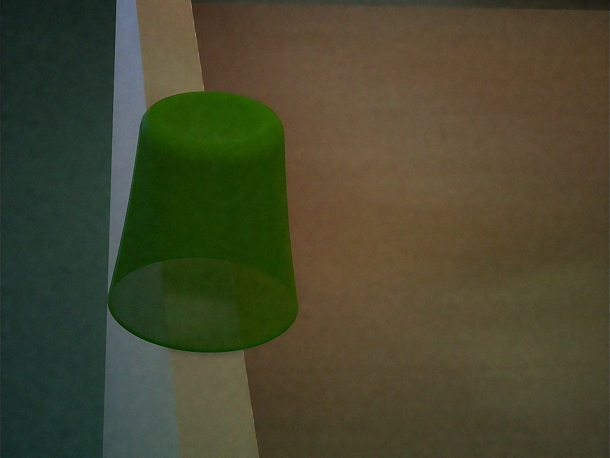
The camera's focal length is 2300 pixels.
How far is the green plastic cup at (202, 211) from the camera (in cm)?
90.8
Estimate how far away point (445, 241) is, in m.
1.120
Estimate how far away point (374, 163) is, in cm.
119.1
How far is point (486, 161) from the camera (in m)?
1.202
